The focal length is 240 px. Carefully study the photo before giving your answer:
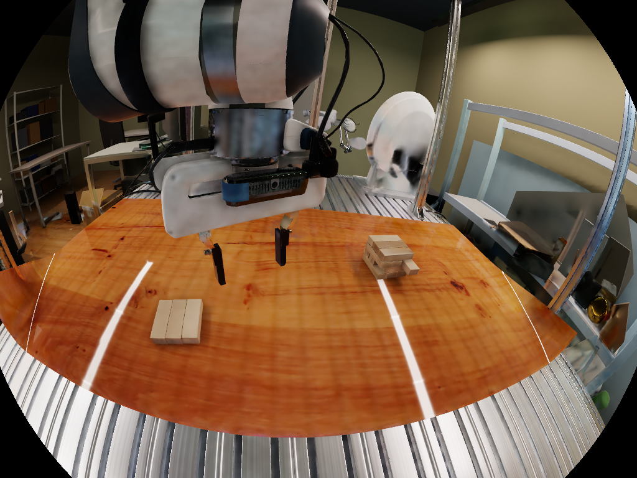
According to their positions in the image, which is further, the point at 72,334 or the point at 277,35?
the point at 72,334

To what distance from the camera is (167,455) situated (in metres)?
0.14

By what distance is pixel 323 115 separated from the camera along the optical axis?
0.92 m

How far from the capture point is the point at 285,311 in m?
0.36

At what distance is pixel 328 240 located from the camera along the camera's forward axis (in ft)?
1.86

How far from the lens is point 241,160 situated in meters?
0.21

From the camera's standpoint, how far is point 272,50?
0.293 ft

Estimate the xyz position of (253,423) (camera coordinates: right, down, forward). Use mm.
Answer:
(-73, 206, 201)

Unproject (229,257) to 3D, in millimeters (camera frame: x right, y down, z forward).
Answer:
(-179, 38, 453)

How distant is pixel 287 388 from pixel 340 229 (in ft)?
1.45

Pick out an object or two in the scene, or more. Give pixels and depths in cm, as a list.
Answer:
- block (190, 329): 27.8 cm

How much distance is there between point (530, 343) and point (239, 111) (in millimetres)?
623

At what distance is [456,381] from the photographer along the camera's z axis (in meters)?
0.27

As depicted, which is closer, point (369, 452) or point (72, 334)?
point (369, 452)

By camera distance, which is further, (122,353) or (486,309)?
(486,309)

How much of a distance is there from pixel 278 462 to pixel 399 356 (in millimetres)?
223

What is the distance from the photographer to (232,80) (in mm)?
102

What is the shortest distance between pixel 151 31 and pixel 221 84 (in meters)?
0.05
